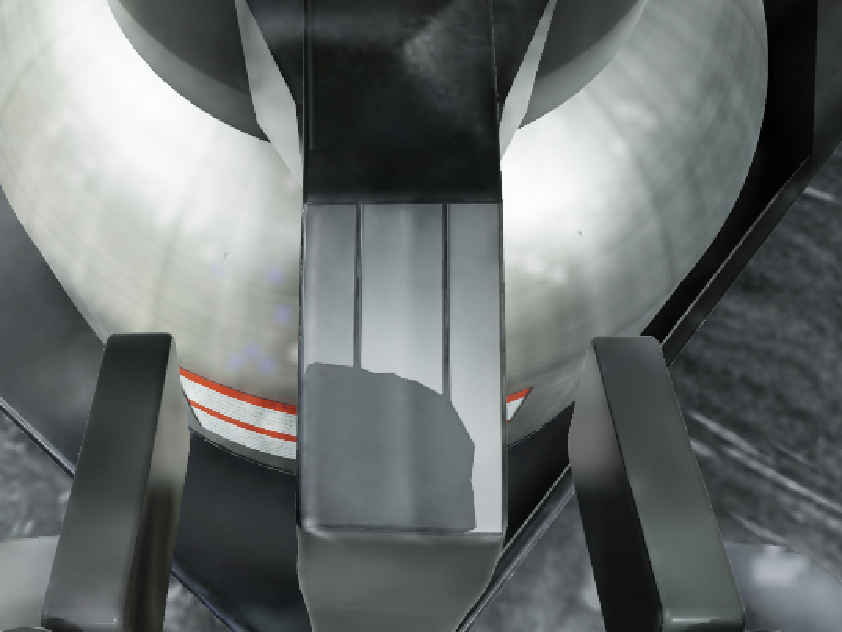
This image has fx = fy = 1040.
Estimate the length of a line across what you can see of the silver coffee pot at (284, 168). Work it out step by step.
Real size ≈ 12.7 cm
Edges: (23, 228), (721, 228)
Apparent size = 721 - 23 = 698 px
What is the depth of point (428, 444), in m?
0.12
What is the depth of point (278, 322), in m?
0.17
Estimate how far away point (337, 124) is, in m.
0.12
